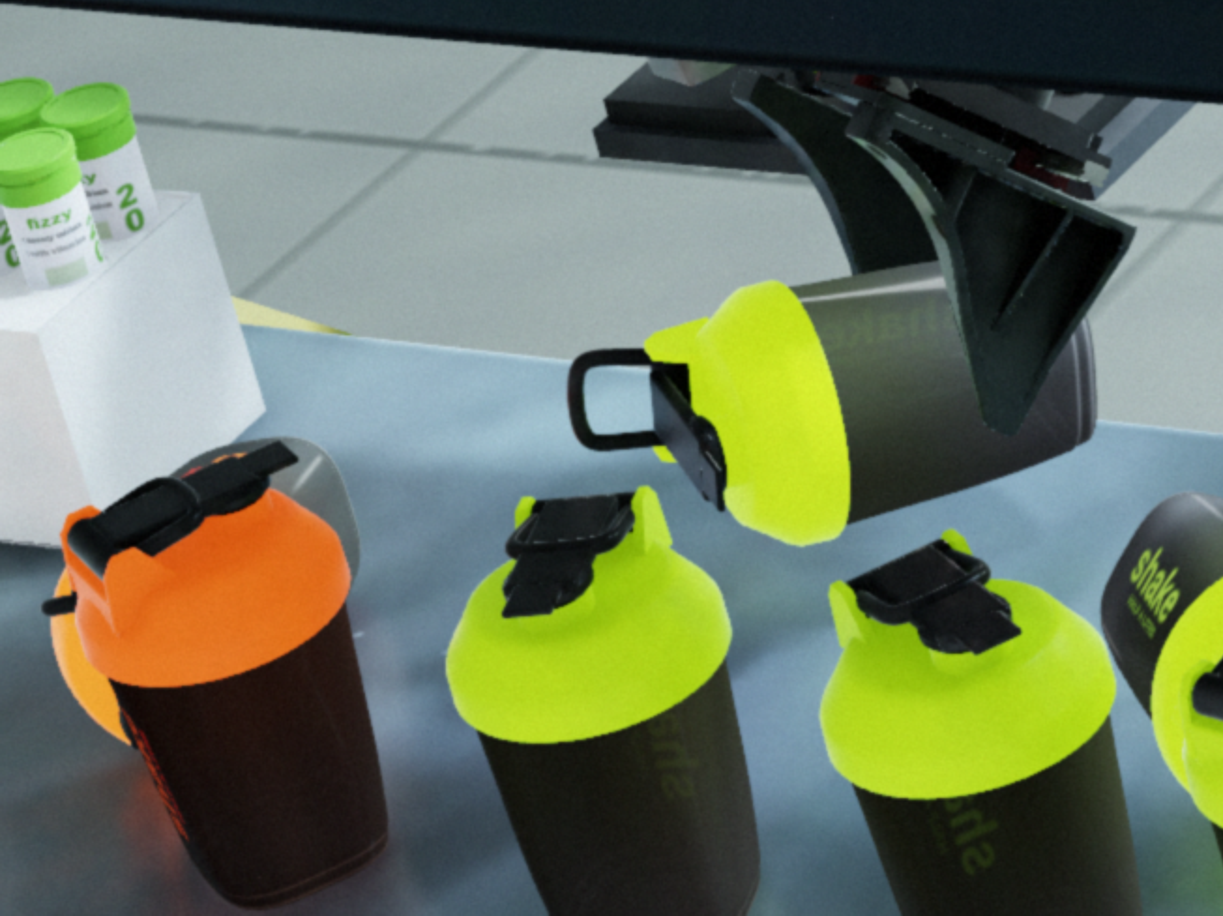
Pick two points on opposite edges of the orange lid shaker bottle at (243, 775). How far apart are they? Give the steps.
True size ≈ 7.0 cm
Edges: (162, 801), (374, 734)
Size in pixels = √((374 − 162)² + (801 − 734)²) = 222 px
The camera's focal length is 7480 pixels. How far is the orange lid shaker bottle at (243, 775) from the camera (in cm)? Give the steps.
Distance from the camera = focal length × true size ÷ size in pixels = 7480 × 7.0 ÷ 222 = 235.9 cm
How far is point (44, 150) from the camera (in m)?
2.594
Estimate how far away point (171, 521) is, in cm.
232.8
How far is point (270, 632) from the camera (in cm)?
232.0
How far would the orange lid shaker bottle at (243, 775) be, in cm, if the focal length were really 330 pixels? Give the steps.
Distance from the camera = focal length × true size ÷ size in pixels = 330 × 7.0 ÷ 222 = 10.4 cm
